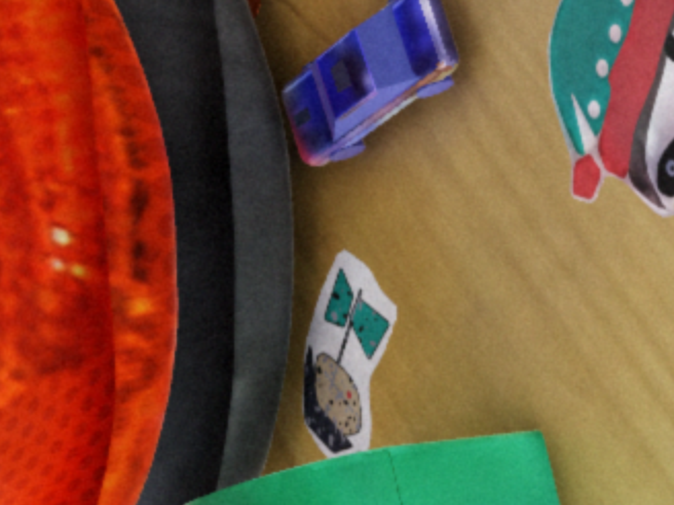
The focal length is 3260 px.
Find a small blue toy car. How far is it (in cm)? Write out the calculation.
Location: (348, 79)
Opposite edges: (342, 37), (397, 112)
Span in the image = √((397 − 342)² + (112 − 37)²) = 93 px
Real span ≈ 2.5 cm
Distance = focal length × real span / span in the image = 3260 × 2.5 / 93 = 87.6 cm
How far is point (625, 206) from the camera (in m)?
0.831
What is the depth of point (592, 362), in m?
0.851
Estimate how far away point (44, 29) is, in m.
0.924
